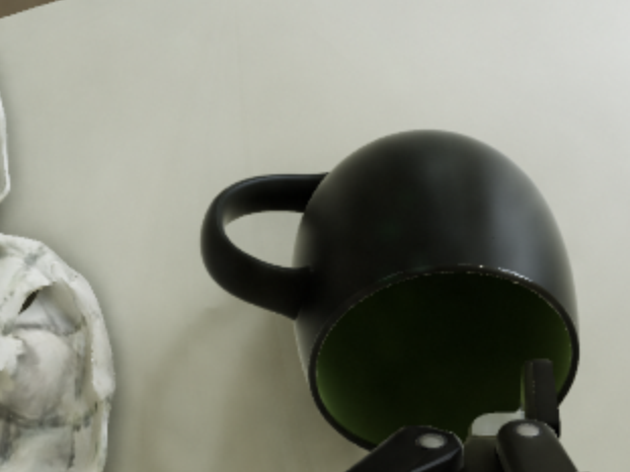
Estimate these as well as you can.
what is distance of the spot at (556, 304) to the camera
Measure in centimeters.
18.1 cm or so.
Estimate the camera's range to the cup at (412, 306). Measure in centimeters.
It's 29.8 cm away.
What depth would a depth sensor at the camera report for the spot at (389, 339)? Measure in centimeters.
The depth is 28.6 cm.
depth from camera for the spot at (438, 308)
Measure in centimeters.
About 29.5 cm.
From this vantage point, how far off is the spot at (118, 300)? Measure in centimeters.
That's 28.8 cm.
Can you tell how far the spot at (574, 308) is from the camera? Measure in centimeters.
19.2 cm from the camera.
